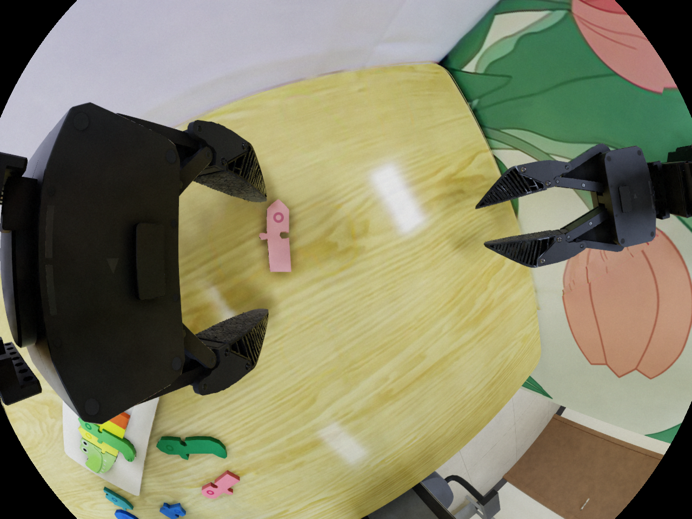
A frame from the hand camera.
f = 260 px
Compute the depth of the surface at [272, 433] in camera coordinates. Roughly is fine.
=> 24 cm
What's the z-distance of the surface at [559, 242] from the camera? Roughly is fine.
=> 17 cm
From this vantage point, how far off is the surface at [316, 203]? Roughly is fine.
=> 25 cm
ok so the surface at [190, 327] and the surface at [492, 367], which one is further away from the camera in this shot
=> the surface at [492, 367]
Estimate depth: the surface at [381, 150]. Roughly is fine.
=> 27 cm
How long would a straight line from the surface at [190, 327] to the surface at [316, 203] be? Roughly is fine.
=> 18 cm
